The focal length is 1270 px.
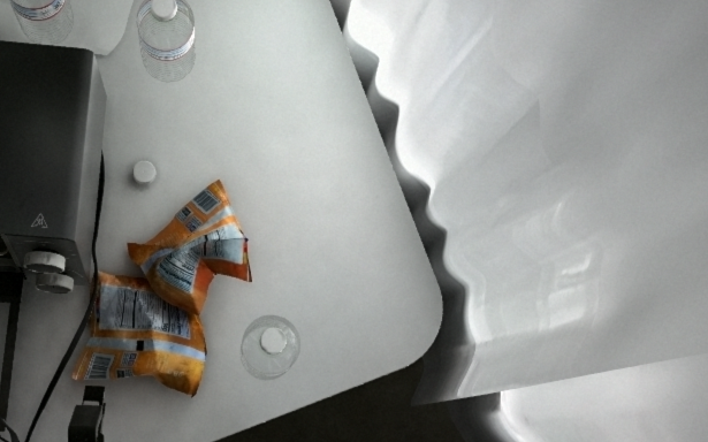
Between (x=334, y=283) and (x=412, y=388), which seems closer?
(x=334, y=283)

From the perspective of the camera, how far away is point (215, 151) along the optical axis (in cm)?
152.3

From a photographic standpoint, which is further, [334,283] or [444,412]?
[444,412]

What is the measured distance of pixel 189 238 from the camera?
4.723ft

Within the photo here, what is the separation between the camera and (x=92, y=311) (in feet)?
4.804

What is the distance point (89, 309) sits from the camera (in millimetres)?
1431

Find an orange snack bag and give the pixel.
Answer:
(196, 245)

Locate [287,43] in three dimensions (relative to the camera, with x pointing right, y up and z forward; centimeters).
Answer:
(-8.1, 21.7, 155.6)

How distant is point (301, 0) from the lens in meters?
1.567

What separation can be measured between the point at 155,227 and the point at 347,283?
23.5 cm

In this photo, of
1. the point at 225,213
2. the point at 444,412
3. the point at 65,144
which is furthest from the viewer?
the point at 444,412

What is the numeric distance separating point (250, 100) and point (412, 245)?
263mm

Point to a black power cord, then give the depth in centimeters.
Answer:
(68,353), 141.0 centimeters

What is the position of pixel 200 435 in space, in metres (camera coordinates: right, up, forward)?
(-0.177, -0.248, 1.465)

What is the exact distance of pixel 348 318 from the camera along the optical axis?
150.7 cm

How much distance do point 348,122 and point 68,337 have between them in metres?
0.419

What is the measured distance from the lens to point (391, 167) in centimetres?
154.4

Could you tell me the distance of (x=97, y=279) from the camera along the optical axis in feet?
4.721

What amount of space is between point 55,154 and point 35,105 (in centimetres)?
5.6
